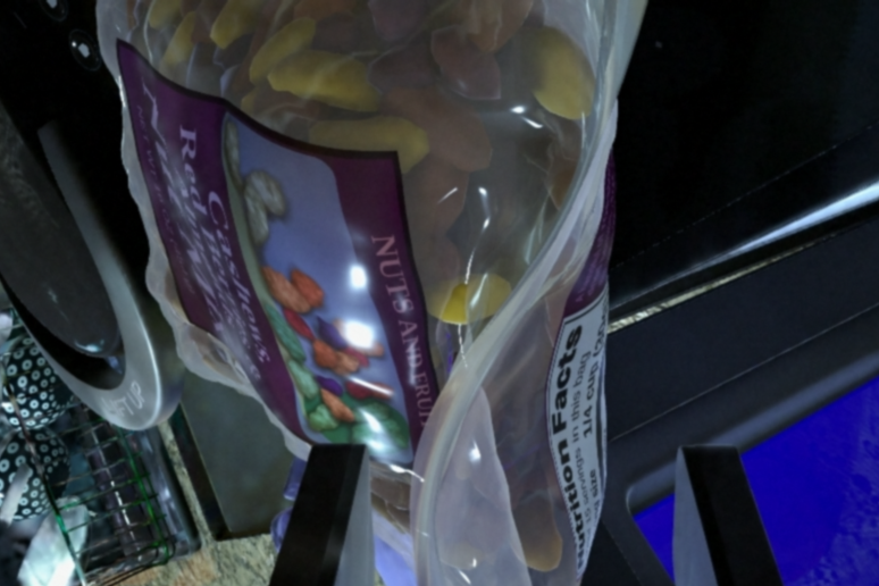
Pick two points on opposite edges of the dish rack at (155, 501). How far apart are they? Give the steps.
True span ≈ 13.1 cm
Edges: (42, 482), (164, 444)
Span in pixels = √((164 − 42)² + (482 − 444)²) = 128 px
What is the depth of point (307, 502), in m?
0.14
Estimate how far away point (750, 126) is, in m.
0.20
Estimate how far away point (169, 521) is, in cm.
134.9
